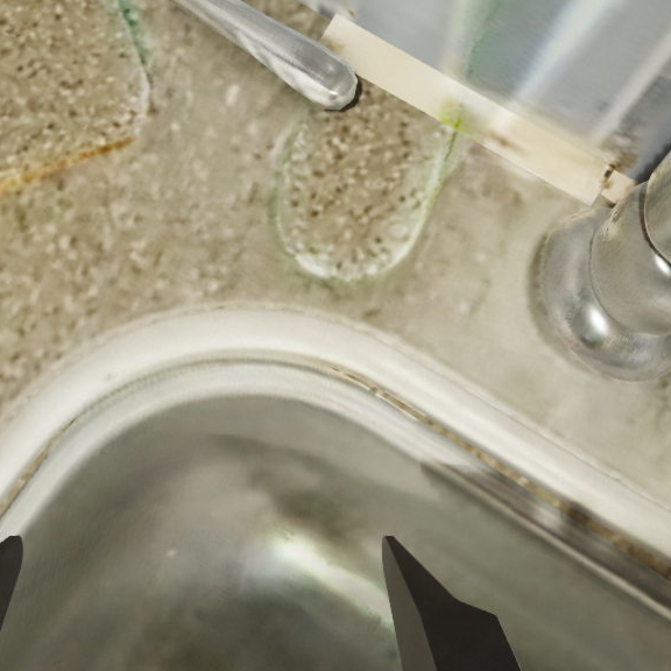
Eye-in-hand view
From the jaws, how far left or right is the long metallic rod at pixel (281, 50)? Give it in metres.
Right 0.021 m.

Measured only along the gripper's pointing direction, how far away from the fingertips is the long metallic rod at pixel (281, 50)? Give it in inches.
About 5.1 in.

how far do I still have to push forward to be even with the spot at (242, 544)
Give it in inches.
About 7.0 in.

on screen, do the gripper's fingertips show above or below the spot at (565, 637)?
Above.

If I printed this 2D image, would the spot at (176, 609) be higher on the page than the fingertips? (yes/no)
No.

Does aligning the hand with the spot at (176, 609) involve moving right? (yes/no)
No.

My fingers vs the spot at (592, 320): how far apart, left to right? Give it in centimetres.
Right 11.3 cm.

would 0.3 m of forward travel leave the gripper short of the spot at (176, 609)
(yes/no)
No.

